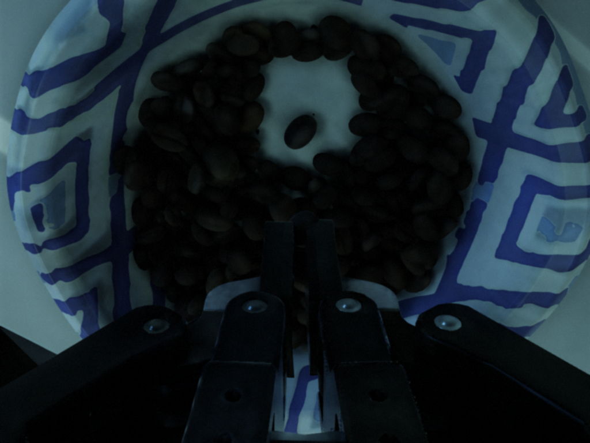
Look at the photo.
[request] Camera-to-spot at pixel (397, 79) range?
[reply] about 189 mm
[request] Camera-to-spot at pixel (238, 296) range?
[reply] about 131 mm
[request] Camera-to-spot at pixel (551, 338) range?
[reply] about 234 mm
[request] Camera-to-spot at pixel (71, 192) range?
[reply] about 176 mm
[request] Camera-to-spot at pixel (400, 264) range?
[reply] about 205 mm
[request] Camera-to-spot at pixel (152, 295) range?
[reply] about 203 mm
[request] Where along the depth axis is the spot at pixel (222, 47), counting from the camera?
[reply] about 179 mm
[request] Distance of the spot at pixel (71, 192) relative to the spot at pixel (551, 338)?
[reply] about 170 mm
